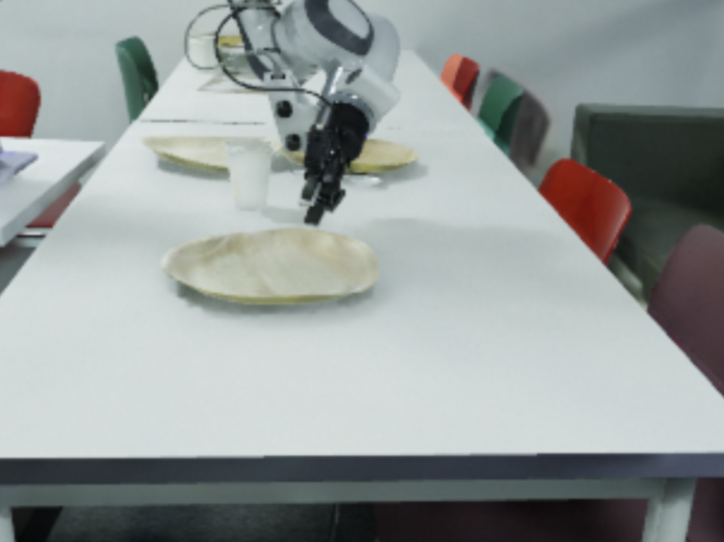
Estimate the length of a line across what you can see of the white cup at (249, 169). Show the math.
Physical span ≈ 11.3 cm
Endpoints: (249, 139), (249, 210)
Apparent span = 210 − 139 = 71 px
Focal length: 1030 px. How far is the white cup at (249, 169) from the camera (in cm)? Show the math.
Depth = focal length × physical span ÷ apparent span = 1030 × 11.3 ÷ 71 = 163.9 cm
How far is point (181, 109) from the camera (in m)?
2.311
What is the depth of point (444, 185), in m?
1.766
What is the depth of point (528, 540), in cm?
129.8
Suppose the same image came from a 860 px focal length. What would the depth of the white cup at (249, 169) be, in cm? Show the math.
Depth = focal length × physical span ÷ apparent span = 860 × 11.3 ÷ 71 = 136.9 cm
